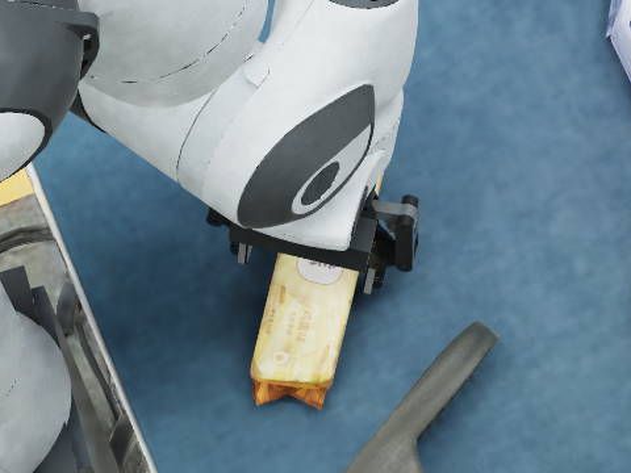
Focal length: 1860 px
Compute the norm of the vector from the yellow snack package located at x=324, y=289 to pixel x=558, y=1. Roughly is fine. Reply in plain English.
My estimate is 0.3 m.
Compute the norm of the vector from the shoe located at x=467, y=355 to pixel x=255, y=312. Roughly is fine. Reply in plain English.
My estimate is 0.2 m.
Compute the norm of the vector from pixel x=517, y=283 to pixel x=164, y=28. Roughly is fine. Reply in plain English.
My estimate is 0.6 m.
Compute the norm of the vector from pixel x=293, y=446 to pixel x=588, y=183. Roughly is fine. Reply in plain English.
My estimate is 0.3 m.
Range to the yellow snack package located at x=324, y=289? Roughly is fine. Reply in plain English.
Around 1.3 m.
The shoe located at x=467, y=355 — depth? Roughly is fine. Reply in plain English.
The shoe located at x=467, y=355 sits about 1.3 m away.
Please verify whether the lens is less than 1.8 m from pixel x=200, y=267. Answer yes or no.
yes
